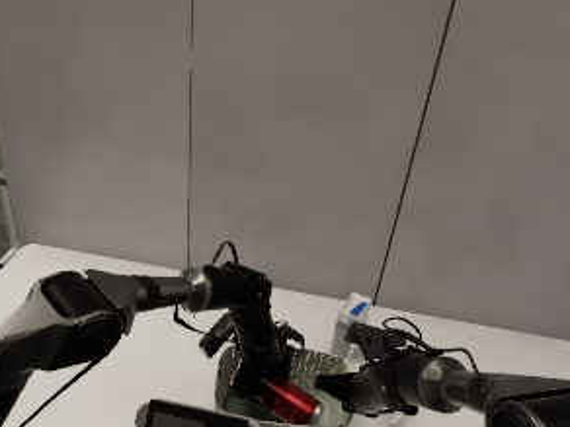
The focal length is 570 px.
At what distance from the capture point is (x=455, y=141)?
3.228 ft

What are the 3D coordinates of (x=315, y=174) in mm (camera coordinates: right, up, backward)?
(54, 72, -1057)

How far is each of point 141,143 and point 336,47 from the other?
410 mm

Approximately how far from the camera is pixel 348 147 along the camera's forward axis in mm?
1018

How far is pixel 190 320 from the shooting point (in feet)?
3.618

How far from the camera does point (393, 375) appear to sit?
0.636 metres

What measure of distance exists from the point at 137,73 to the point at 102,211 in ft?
1.075

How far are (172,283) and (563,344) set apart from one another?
85.6 centimetres

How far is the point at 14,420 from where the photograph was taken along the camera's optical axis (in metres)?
0.872

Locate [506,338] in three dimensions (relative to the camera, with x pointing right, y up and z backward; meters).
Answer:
(0.439, -0.249, -1.155)

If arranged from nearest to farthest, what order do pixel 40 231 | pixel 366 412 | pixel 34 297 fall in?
pixel 34 297 → pixel 366 412 → pixel 40 231

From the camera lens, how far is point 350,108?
98.0cm

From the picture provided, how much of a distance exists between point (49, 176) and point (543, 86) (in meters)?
0.929

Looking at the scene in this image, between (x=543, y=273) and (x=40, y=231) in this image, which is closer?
(x=543, y=273)

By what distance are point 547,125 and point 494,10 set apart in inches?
8.25

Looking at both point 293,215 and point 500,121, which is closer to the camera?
point 500,121

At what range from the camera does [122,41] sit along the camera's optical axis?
97.6cm

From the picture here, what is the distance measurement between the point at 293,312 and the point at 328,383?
363 mm

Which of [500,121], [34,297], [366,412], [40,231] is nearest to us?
[34,297]

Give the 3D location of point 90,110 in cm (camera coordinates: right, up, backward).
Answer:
(-36.9, 19.6, -105.5)

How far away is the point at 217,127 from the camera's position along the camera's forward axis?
40.78 inches

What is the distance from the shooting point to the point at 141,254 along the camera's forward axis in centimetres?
122.4

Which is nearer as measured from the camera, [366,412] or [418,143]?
[366,412]
